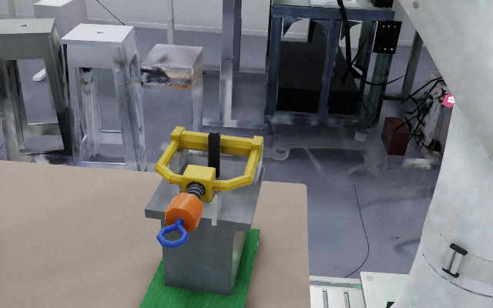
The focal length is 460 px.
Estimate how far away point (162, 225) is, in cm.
43.3
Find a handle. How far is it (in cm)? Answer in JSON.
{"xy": [183, 142], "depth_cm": 47.3}
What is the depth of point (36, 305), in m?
0.46
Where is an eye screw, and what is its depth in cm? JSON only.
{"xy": [182, 222], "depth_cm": 36.5}
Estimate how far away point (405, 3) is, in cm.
35.0
